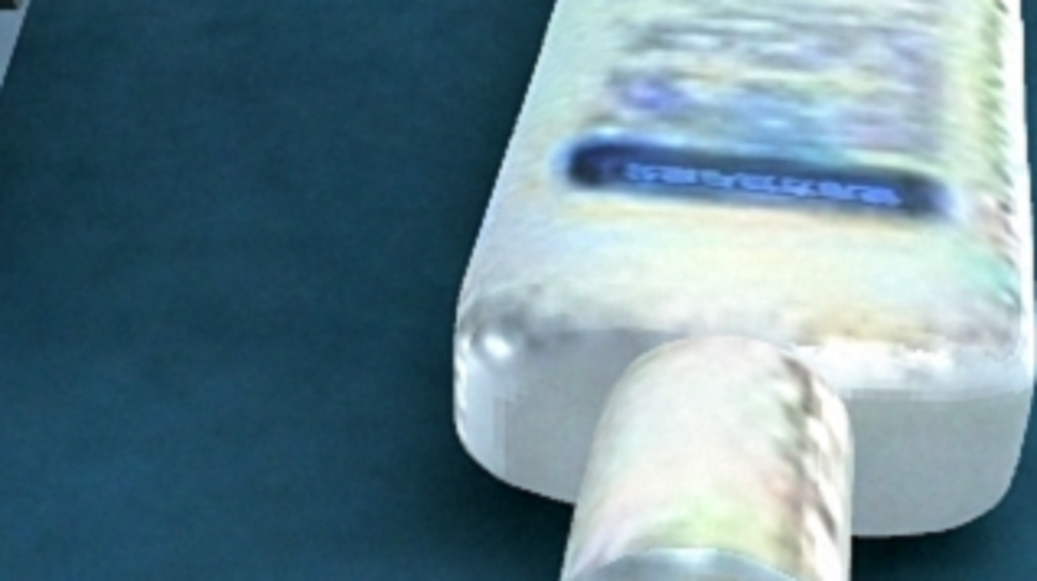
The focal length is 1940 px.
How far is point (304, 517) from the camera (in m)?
0.243
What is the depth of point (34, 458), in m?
0.251
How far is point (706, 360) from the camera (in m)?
0.216
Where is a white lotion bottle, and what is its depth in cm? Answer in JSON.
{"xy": [745, 96], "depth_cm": 26.0}
